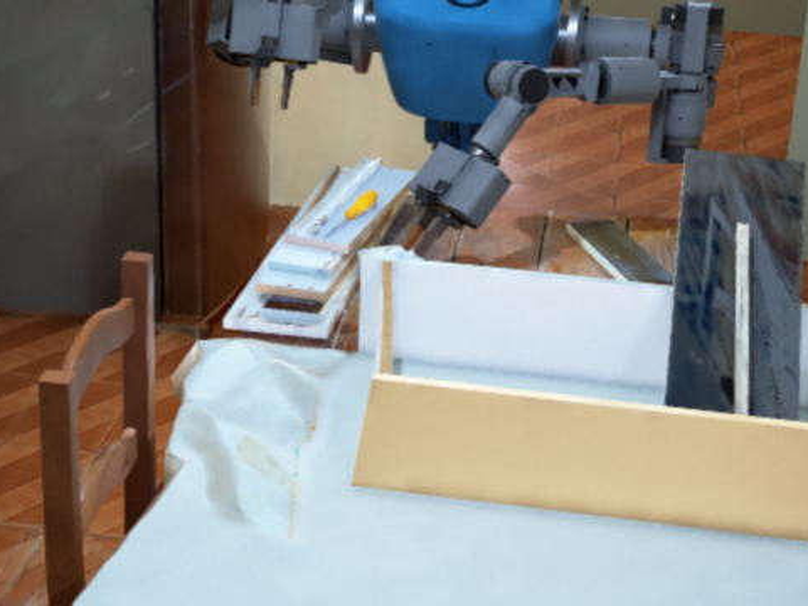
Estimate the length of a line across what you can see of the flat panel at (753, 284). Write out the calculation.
Physical span ~ 16.3 cm
Opposite edges: (675, 278), (800, 289)
Span in pixels = sqrt((800 - 675)**2 + (289 - 278)**2) = 125 px
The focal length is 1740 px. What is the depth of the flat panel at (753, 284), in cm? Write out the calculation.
Depth = focal length * physical span / span in pixels = 1740 * 16.3 / 125 = 226.9 cm
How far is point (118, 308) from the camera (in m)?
2.057
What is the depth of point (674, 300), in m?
2.244
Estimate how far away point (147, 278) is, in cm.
210.1
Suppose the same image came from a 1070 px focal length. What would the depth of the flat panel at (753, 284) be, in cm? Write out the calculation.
Depth = focal length * physical span / span in pixels = 1070 * 16.3 / 125 = 139.5 cm
